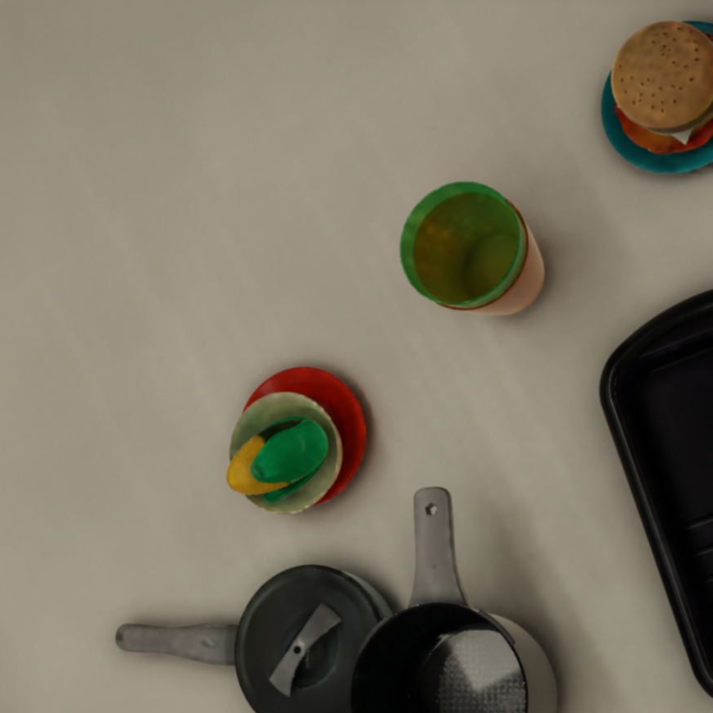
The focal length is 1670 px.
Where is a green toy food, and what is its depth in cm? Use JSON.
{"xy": [282, 457], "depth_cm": 109.9}
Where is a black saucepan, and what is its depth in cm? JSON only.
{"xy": [418, 672], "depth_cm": 109.5}
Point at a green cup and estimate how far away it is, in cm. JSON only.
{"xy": [463, 242], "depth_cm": 109.5}
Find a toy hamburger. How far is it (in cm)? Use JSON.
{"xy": [674, 91], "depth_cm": 101.2}
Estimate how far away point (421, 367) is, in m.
1.13
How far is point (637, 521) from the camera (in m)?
1.05
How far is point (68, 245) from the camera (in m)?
1.27
